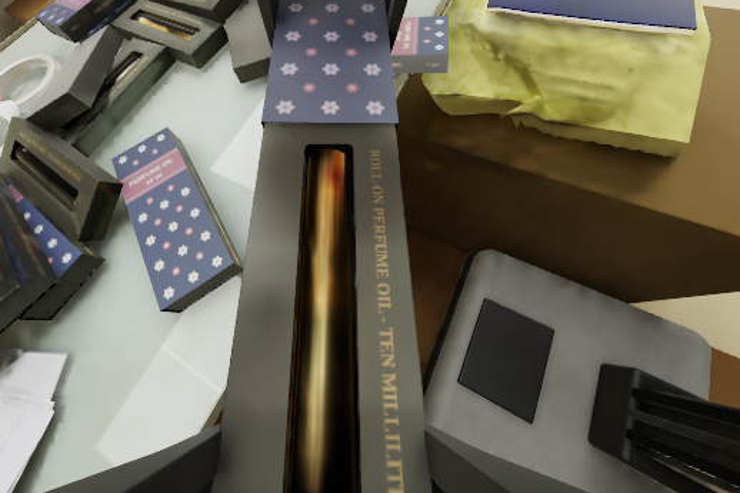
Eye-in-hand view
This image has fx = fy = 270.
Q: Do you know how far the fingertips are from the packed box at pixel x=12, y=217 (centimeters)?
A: The distance separating the packed box at pixel x=12, y=217 from the fingertips is 30.7 centimeters.
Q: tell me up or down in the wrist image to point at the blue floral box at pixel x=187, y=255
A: Per the wrist feed, pointing the jaws at the blue floral box at pixel x=187, y=255 needs a move up.
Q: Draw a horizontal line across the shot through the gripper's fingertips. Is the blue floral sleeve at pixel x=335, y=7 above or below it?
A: In the shot, the blue floral sleeve at pixel x=335, y=7 is above the gripper's fingertips.
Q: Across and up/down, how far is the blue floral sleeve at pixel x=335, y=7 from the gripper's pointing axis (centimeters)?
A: The alignment correction needed for the blue floral sleeve at pixel x=335, y=7 in the gripper's own frame is 0.4 centimeters to the right and 19.3 centimeters up.
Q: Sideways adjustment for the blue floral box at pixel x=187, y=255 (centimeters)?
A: The lateral offset of the blue floral box at pixel x=187, y=255 from the gripper fingertips is 10.7 centimeters to the left.
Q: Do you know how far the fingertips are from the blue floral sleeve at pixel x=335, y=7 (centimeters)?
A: The blue floral sleeve at pixel x=335, y=7 lies roughly 19.8 centimeters from the fingertips.
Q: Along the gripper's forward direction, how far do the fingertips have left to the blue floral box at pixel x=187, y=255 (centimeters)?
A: To be level with the blue floral box at pixel x=187, y=255, the gripper must still advance 11.3 centimeters.
